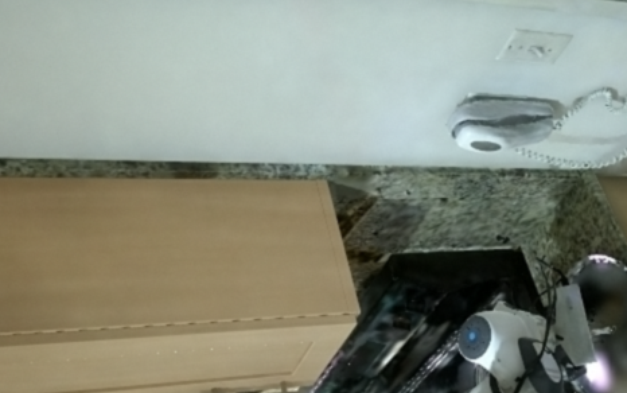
straight-line distance the white coiled telephone cable at (606, 93) to the light switch at (556, 46):
0.19 meters
straight-line distance the white telephone handset at (513, 140) to point (351, 374):
0.92 meters
straight-line distance point (233, 244) to point (51, 302):
0.30 meters
straight-line distance point (287, 303) to point (342, 389):
0.92 meters
straight-line distance point (376, 207) to point (419, 350):
0.62 meters
the white telephone handset at (513, 140) observed depth:
1.42 meters
